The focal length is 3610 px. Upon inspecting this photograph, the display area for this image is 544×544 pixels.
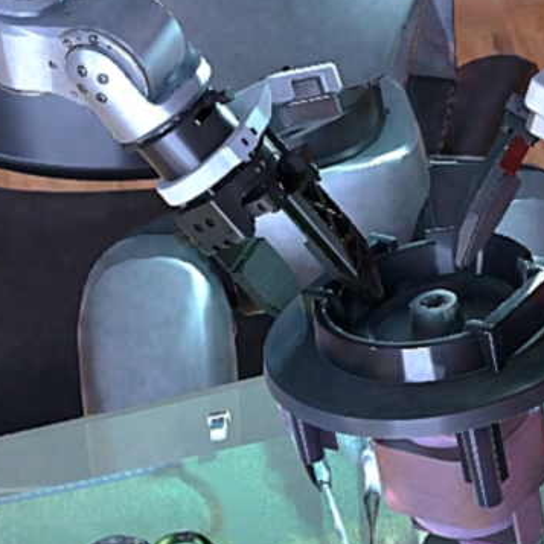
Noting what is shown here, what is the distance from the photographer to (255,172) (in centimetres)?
183.0

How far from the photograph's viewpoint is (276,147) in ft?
6.09

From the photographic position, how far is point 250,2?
2082mm

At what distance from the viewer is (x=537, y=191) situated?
2219 mm

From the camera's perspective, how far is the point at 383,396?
1785mm

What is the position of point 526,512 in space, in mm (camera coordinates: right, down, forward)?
(131, 124, 1867)

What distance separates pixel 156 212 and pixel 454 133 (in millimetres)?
339

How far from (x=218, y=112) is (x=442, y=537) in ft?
0.87

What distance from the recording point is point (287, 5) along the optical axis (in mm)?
2086

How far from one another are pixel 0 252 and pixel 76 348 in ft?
0.58

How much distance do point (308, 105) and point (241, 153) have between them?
7.0cm

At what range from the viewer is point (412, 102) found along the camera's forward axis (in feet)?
9.17

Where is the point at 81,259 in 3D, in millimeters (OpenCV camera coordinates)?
(-157, -10, 2978)

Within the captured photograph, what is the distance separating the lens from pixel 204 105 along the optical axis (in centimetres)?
182.9
